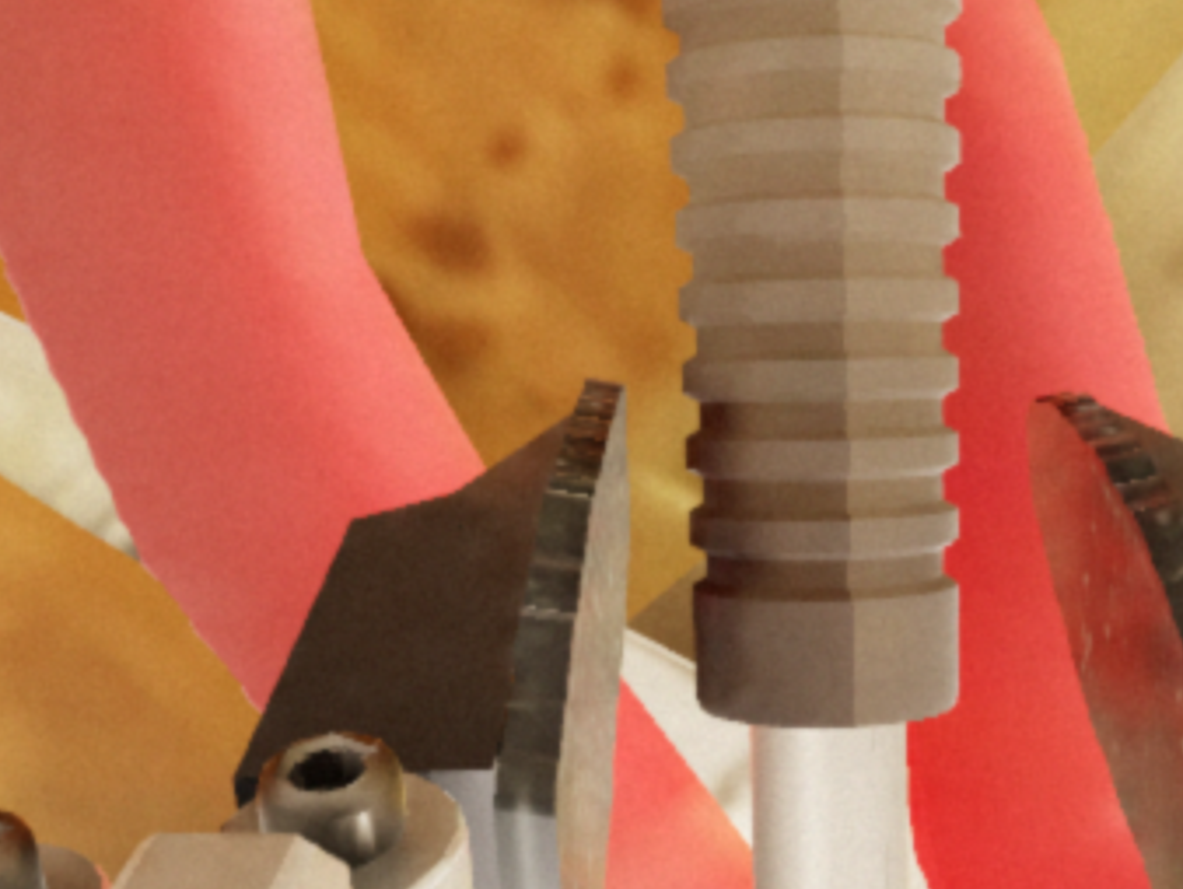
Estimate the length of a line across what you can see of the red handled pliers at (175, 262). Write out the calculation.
Real size ≈ 2.5 cm
Edges: (25, 314), (349, 202)
Size in the image = sqrt((349 - 25)^2 + (314 - 202)^2) = 343 px
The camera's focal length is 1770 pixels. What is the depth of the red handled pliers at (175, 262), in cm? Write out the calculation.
Depth = focal length * real size / size in the image = 1770 * 2.5 / 343 = 12.9 cm
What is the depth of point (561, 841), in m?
0.077
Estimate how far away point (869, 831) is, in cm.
12.8
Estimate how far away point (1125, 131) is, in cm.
15.9
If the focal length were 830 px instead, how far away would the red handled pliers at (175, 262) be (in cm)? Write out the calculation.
Depth = focal length * real size / size in the image = 830 * 2.5 / 343 = 6.0 cm
